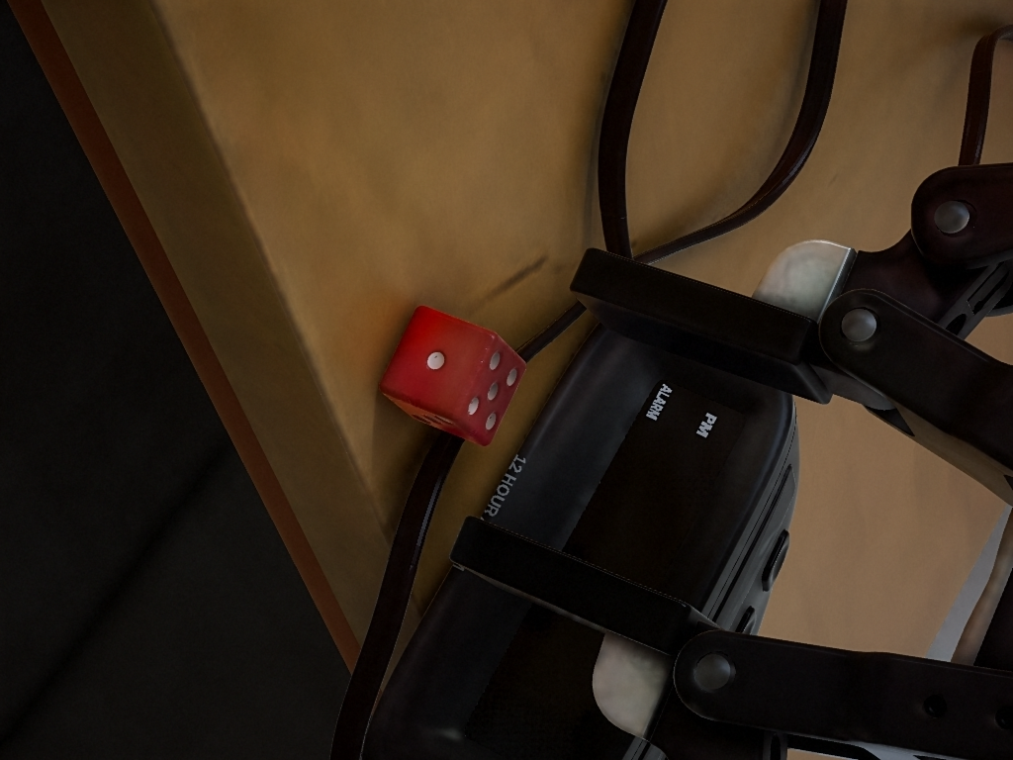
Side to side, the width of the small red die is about 2.0 centimeters.
